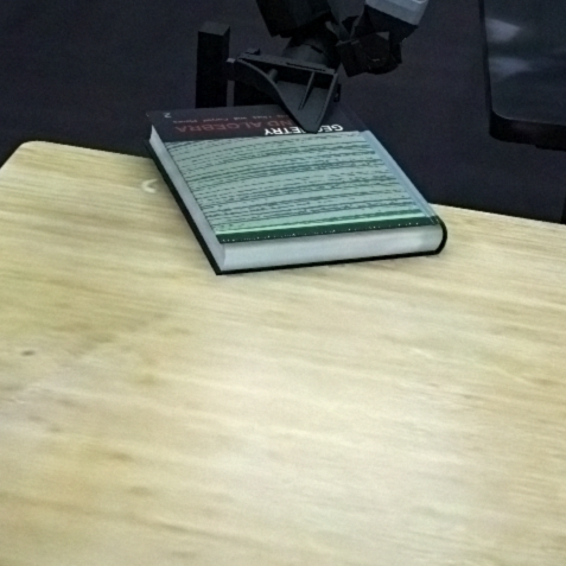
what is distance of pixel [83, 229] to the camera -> ~129.2 cm
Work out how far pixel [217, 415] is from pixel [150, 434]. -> ~5.2 cm
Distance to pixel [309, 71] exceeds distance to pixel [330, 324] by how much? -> ~26.8 cm
